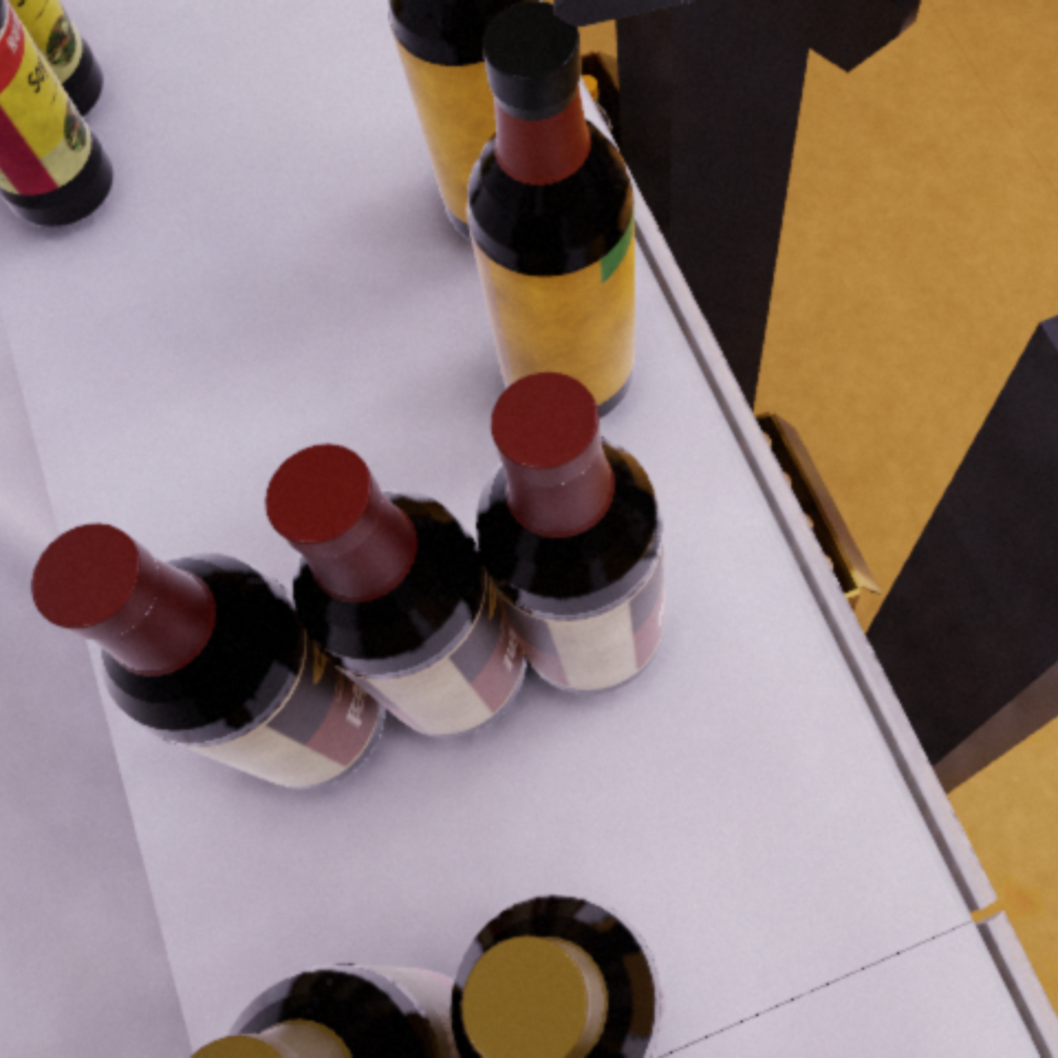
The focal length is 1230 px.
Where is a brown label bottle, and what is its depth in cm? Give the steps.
Position in the image: (585, 627)
Edges: (476, 536), (663, 530)
Size in the image = sqrt((663 - 476)^2 + (536 - 530)^2) = 187 px
Real size ≈ 6.8 cm
Distance = focal length * real size / size in the image = 1230 * 6.8 / 187 = 44.7 cm
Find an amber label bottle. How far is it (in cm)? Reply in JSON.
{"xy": [519, 236], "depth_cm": 48.1}
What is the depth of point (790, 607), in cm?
59.5
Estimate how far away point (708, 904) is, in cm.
54.8
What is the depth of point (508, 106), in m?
0.432
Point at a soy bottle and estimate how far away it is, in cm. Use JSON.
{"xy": [20, 91], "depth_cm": 60.9}
